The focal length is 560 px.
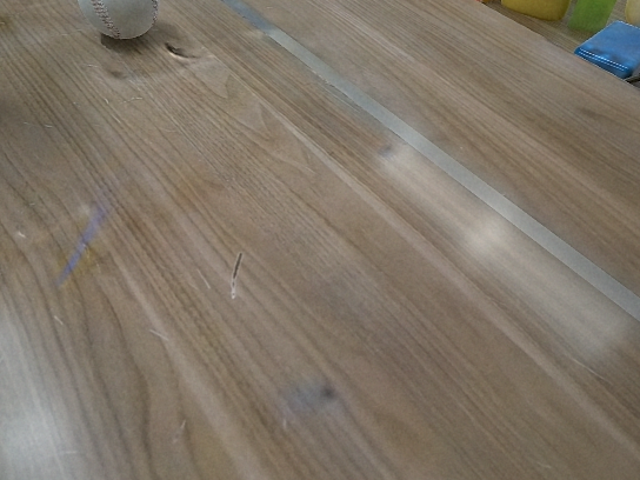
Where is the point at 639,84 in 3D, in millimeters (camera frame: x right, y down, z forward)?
(397, -194, 669)

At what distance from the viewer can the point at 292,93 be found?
51.7cm

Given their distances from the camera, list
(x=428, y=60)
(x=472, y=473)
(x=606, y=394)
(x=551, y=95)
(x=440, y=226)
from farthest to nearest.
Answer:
(x=428, y=60) > (x=551, y=95) > (x=440, y=226) > (x=606, y=394) > (x=472, y=473)

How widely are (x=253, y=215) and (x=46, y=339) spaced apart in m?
0.15

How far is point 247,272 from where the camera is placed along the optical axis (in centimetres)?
36.7

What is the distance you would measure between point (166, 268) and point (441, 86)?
0.32m

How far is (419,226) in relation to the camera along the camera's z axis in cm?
40.2

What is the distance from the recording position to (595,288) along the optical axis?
0.37 m

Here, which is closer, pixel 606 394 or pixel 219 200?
pixel 606 394

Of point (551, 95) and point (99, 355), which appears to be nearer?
point (99, 355)

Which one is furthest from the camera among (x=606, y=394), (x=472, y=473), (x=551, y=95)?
(x=551, y=95)

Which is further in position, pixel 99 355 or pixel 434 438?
pixel 99 355

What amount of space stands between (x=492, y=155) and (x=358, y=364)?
23.7cm

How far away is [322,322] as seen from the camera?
1.118 ft

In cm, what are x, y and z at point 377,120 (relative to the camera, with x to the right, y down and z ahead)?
(5.1, -10.6, 49.3)

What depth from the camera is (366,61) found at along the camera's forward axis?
1.850ft

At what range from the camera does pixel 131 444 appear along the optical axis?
0.29 metres

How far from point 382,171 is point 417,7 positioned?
31.5cm

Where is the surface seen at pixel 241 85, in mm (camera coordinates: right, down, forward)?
(-72, -143, 522)

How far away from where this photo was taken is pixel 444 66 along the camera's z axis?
565 mm

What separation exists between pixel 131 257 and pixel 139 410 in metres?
0.11

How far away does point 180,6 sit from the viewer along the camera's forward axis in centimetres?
62.8

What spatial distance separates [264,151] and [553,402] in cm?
28.3
